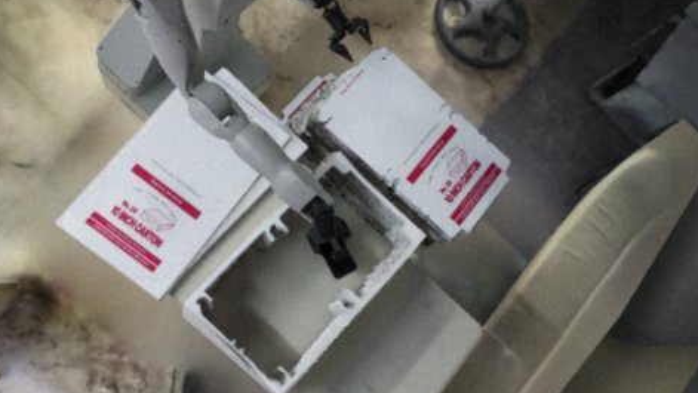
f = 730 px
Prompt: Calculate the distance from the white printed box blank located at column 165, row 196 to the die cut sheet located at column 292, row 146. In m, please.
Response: 0.43 m

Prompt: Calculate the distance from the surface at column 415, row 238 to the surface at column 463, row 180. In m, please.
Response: 0.27 m

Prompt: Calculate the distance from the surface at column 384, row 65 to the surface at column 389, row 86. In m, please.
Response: 0.07 m

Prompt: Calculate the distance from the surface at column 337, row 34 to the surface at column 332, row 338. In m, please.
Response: 0.92 m

